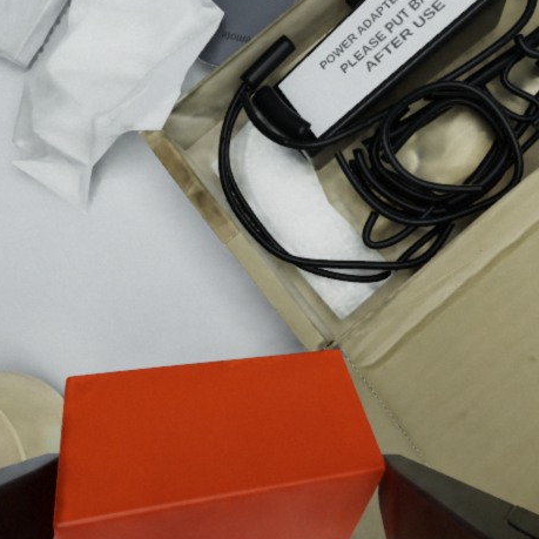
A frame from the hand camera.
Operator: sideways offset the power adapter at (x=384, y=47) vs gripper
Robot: 2 inches to the right
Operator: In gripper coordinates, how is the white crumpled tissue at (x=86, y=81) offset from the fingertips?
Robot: 4 inches to the left, then 4 inches up, then 8 inches forward
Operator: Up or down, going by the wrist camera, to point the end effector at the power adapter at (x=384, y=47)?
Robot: up
